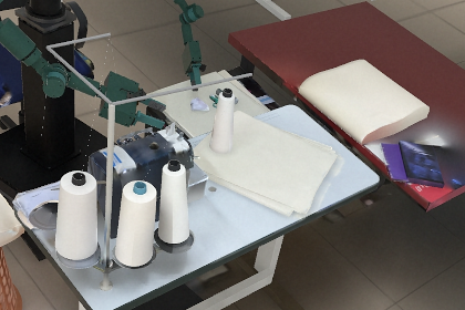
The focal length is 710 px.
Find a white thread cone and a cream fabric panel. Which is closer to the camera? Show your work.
White thread cone: at (71, 209), depth ≈ 179.1 cm
Cream fabric panel: at (282, 162), depth ≈ 256.8 cm
Depths: 179.1 < 256.8
Closer to the camera: white thread cone
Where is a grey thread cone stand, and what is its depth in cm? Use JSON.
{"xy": [89, 262], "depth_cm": 192.7}
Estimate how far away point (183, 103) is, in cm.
293.9
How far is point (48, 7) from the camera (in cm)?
239.5
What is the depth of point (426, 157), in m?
2.76
